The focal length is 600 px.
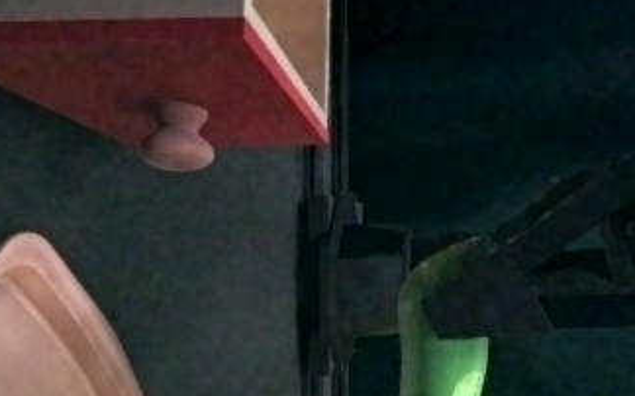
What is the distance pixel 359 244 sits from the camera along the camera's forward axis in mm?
650

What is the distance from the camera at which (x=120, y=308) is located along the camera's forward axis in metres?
0.30

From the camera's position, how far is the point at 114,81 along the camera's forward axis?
0.654 feet

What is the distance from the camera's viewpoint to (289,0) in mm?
279

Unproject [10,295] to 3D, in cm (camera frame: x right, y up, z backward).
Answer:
(-10.1, -3.4, -22.8)

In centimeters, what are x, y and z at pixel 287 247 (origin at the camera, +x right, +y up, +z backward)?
(-2.3, -4.9, -59.6)

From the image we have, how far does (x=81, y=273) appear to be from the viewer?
0.890ft

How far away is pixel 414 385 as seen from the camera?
182mm

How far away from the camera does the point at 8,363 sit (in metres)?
0.23

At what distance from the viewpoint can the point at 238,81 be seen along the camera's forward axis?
193 millimetres

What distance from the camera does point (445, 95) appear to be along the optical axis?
0.84m

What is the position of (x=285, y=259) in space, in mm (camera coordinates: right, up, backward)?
(-24, -60, -588)
